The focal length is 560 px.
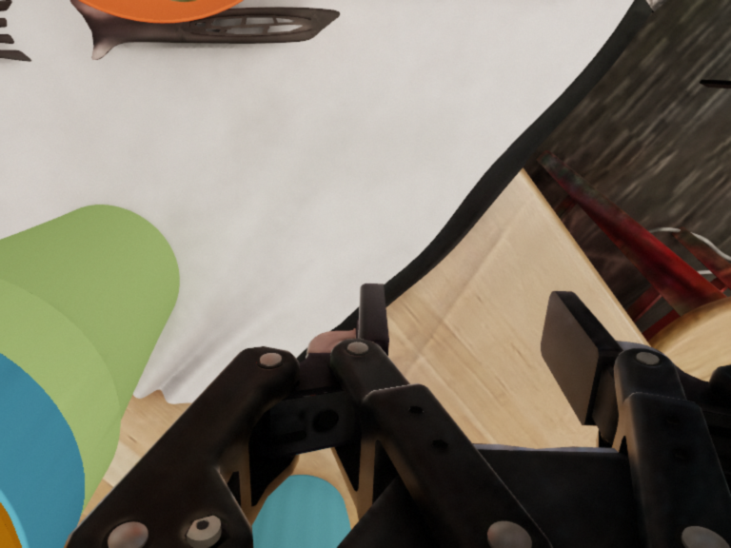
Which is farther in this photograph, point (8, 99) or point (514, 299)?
point (514, 299)

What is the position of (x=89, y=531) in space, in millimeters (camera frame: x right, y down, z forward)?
(-36, 34, 73)

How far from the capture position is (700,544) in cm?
6.9

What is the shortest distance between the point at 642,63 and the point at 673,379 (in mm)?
1332

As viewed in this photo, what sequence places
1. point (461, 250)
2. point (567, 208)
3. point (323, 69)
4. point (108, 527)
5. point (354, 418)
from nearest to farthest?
point (108, 527), point (354, 418), point (323, 69), point (461, 250), point (567, 208)

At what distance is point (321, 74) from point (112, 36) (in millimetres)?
90

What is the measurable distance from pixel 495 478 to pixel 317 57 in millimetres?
210

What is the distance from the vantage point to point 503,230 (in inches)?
11.19

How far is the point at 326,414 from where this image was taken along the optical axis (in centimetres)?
11.8

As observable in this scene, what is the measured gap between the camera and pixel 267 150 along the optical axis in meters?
0.25

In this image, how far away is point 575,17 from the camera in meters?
0.26

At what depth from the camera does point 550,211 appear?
28.3 cm

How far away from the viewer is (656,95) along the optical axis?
1.25 metres

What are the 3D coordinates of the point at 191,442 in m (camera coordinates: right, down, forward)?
(-0.028, 0.028, 0.091)

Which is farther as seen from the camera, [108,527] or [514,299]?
[514,299]

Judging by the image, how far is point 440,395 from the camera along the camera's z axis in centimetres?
31.6

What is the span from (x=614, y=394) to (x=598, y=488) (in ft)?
0.14
